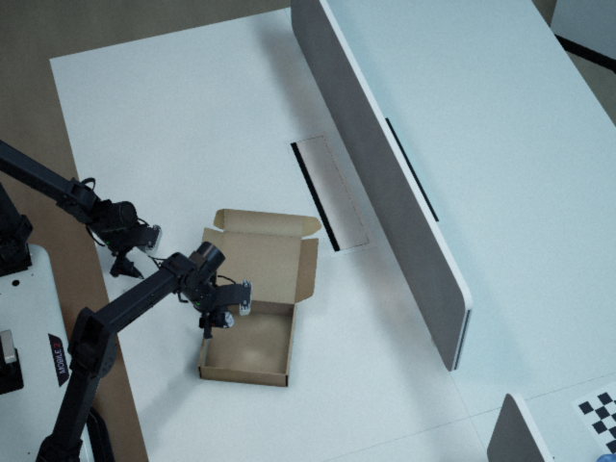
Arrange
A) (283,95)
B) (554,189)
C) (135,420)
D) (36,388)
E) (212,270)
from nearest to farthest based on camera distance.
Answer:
(212,270) → (36,388) → (554,189) → (283,95) → (135,420)

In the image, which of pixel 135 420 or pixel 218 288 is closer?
pixel 218 288

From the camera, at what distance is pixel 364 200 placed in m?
2.622

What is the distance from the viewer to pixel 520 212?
2604 mm

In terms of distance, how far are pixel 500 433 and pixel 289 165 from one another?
96.8 centimetres

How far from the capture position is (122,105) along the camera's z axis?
2810mm

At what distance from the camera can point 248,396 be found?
2.292 metres

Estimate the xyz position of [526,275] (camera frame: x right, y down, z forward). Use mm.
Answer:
(536, 110, 2489)

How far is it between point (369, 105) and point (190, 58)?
76.1 cm

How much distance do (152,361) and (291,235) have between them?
0.443 metres

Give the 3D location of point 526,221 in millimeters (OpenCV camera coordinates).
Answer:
(555, -23, 2586)

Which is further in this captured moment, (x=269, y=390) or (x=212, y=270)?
(x=269, y=390)

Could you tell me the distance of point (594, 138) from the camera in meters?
2.753

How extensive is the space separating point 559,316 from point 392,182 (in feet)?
1.704

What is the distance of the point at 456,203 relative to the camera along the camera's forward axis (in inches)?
103.08

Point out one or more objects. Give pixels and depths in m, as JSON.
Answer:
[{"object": "hatch cover", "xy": [319, 156], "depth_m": 2.706}]

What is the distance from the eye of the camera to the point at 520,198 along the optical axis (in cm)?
262.9

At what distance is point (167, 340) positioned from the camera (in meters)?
2.375
